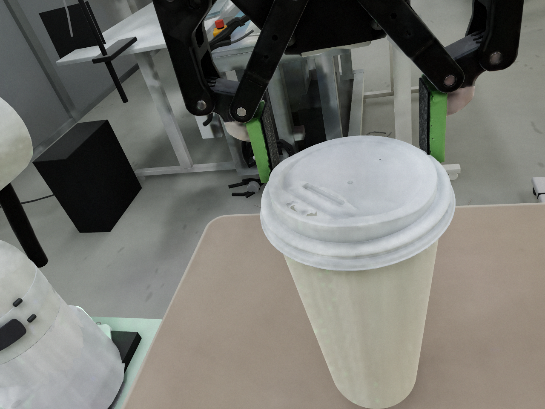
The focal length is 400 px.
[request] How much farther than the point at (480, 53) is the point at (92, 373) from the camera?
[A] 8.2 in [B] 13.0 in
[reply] [B] 13.0 in
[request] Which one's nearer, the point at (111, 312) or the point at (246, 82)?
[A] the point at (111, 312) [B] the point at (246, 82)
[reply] [B] the point at (246, 82)
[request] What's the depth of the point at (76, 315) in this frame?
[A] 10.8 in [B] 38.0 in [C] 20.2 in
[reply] [C] 20.2 in
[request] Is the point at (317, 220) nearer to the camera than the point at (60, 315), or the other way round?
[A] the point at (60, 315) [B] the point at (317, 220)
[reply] [B] the point at (317, 220)
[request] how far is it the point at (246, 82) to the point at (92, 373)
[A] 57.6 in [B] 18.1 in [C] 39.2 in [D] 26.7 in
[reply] [B] 18.1 in
